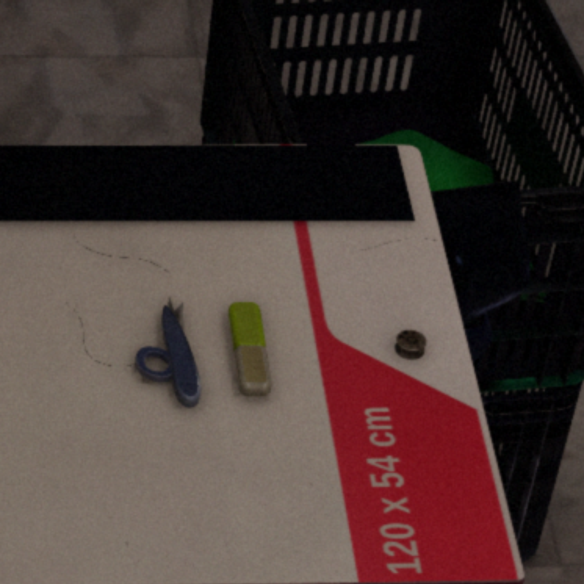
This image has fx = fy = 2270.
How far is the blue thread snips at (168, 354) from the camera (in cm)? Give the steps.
Real span ≈ 4.9 cm
Edge pixels: (134, 363), (190, 350)
Span in pixels = sqrt((190 - 134)^2 + (363 - 350)^2) = 57 px
Distance = focal length * real span / span in pixels = 2270 * 4.9 / 57 = 195.1 cm
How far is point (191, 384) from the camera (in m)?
1.87
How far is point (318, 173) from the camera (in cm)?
209.0
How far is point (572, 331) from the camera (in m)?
2.55
